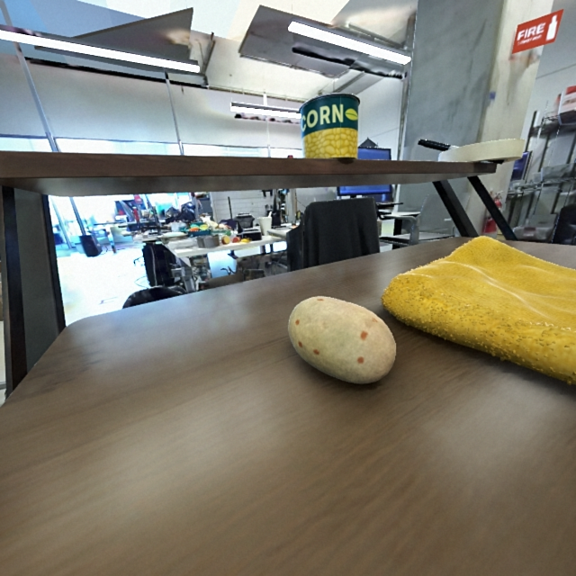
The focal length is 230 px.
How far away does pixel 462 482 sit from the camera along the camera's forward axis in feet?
0.24

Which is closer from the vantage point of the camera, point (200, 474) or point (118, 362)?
point (200, 474)

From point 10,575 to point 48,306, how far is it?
0.651ft

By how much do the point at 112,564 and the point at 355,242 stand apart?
126.7 centimetres

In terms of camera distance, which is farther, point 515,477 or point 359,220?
point 359,220

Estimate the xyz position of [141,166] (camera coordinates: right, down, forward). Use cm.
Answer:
(-10.8, -9.0, 17.0)

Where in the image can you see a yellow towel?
(467, 292)

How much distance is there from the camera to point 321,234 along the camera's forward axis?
1116mm

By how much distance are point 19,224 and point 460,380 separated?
357 mm

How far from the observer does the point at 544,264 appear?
201mm

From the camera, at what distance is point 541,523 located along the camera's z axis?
0.06 meters

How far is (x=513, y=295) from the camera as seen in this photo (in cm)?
13.9

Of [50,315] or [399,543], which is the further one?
[50,315]

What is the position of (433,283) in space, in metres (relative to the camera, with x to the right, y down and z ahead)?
(0.098, -0.003, 0.155)

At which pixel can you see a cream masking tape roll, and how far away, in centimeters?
[484,155], 34.6 centimeters

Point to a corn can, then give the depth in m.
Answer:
(337, 131), 0.234 m

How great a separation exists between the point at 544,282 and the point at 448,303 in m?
0.11

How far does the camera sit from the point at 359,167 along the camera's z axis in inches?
10.23

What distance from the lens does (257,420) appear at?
0.326ft

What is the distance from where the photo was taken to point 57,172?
0.15 metres
